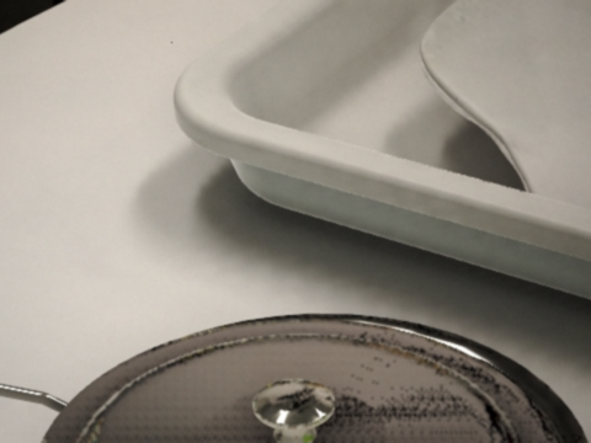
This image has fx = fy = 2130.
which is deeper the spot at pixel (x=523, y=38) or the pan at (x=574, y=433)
That would be the spot at pixel (x=523, y=38).
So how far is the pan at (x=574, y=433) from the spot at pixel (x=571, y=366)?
Approximately 0.069 m.
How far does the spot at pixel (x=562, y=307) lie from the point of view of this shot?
That's 0.480 m.
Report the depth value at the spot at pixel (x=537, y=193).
Approximately 0.479 m.
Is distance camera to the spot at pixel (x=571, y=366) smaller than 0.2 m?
No
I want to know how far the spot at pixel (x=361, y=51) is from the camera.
I'd estimate 0.570 m.
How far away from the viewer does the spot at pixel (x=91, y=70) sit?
I'd say 0.589 m.
